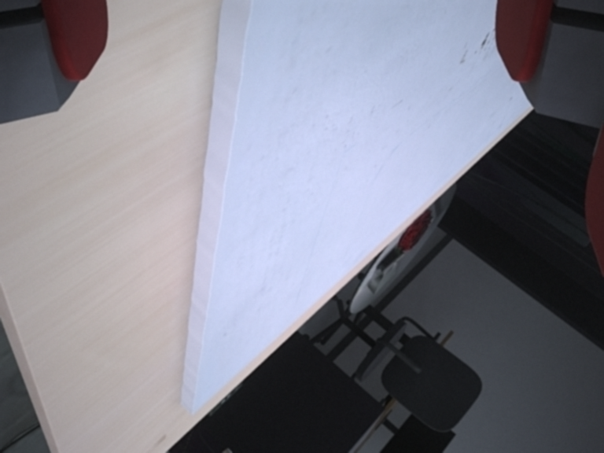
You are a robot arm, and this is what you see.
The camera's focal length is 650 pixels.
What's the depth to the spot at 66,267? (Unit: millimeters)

304 millimeters.

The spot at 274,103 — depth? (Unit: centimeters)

32.5 centimeters.

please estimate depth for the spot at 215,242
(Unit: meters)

0.381 meters.

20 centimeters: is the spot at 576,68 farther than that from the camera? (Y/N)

N.

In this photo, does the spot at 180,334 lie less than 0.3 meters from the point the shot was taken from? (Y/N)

N.

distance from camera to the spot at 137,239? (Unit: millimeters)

338 millimeters.

